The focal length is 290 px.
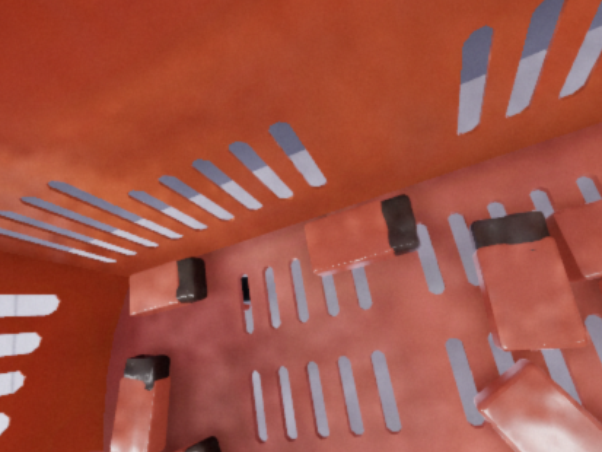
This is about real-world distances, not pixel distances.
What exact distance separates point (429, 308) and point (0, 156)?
0.141m

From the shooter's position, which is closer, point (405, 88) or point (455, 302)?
point (405, 88)

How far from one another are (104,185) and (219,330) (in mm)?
79

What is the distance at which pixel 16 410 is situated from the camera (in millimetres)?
130

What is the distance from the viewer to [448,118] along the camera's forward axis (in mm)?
90

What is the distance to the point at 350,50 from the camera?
0.069 m

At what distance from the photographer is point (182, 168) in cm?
9.8

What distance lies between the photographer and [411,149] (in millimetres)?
101

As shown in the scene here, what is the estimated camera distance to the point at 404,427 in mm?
97

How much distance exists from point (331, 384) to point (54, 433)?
13.8 cm

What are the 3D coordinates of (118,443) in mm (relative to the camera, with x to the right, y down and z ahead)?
(-84, 102, 130)

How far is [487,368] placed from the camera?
0.092 metres

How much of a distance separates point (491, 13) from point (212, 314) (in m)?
0.147

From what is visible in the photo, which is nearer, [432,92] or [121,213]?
[432,92]

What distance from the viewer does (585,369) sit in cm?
8.2

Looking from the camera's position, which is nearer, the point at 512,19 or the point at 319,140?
the point at 512,19

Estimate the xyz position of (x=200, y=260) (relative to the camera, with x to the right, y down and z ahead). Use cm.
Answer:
(-5.0, 1.9, 14.9)

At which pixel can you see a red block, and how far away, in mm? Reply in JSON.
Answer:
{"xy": [360, 238], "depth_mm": 111}
